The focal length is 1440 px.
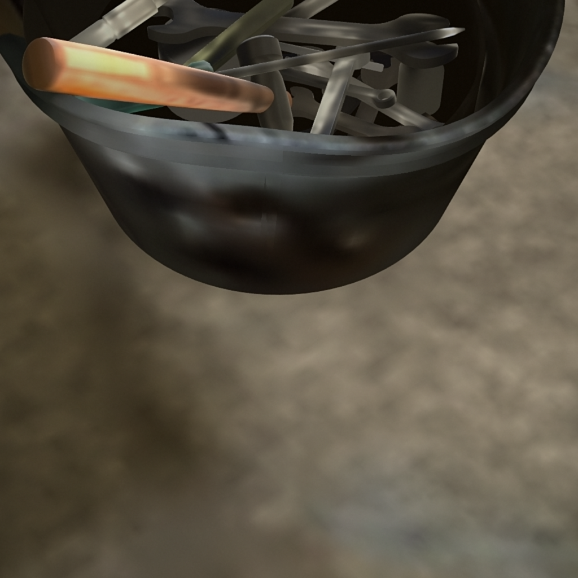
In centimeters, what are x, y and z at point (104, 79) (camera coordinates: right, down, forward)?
(-10.1, -11.4, 78.9)

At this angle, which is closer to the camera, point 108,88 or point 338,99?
point 108,88

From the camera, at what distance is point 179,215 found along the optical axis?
85.7 centimetres

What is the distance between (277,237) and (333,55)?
137 millimetres

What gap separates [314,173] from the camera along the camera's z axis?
78.3 centimetres

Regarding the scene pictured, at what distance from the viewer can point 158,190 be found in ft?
2.756

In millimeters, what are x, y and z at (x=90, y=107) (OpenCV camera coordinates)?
(-108, -99, 787)

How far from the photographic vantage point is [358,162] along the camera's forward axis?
0.781 metres

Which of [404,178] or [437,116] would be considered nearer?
[404,178]

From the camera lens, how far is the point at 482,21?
0.914 meters

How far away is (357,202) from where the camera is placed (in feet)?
2.707

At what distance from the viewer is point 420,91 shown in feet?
3.116

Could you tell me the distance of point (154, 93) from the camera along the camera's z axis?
82.3 centimetres

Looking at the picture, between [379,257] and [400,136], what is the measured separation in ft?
0.476

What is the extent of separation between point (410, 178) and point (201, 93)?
5.35 inches

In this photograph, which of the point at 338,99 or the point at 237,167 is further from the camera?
the point at 338,99

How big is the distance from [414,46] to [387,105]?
0.158ft
